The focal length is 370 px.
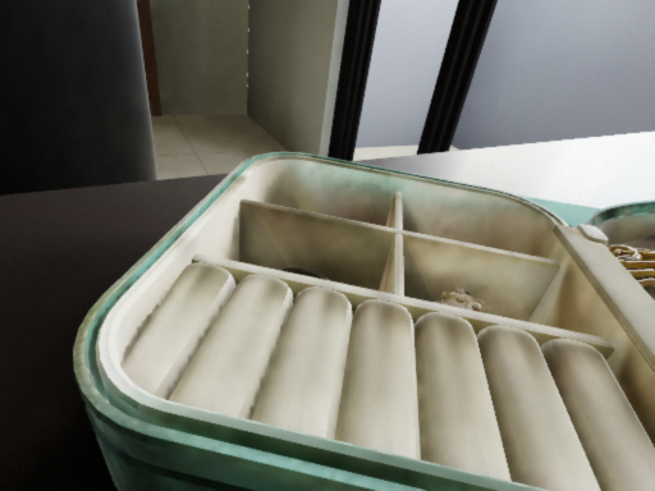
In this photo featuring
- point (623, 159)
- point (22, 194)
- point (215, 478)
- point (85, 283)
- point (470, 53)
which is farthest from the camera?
point (470, 53)

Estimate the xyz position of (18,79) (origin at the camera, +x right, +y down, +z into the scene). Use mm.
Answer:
(-125, -67, 149)

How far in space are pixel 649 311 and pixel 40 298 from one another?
0.455 feet

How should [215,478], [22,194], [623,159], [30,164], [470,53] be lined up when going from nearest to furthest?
[215,478] < [22,194] < [30,164] < [623,159] < [470,53]

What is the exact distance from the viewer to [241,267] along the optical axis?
2.92 inches

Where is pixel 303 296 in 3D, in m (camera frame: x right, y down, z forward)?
(-0.005, 0.010, 0.070)

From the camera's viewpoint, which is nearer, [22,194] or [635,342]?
[635,342]

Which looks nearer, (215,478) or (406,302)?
(215,478)

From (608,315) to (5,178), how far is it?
0.723ft

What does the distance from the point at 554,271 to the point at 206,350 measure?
3.34 inches

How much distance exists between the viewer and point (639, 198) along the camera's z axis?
224mm

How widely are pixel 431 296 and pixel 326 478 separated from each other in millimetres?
71

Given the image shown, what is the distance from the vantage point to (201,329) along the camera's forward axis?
2.43 inches

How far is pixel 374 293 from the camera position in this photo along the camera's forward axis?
7.3 cm

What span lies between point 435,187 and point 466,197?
1.0 centimetres

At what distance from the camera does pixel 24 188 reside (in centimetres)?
16.8

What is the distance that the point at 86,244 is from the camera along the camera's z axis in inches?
4.57

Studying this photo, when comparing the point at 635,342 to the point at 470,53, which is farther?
the point at 470,53

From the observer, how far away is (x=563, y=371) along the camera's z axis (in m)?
0.064

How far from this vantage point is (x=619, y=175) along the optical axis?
10.20 inches

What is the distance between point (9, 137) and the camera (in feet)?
0.511

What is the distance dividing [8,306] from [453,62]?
1.365 meters

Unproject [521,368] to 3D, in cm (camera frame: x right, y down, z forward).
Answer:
(3.2, 2.1, 6.1)
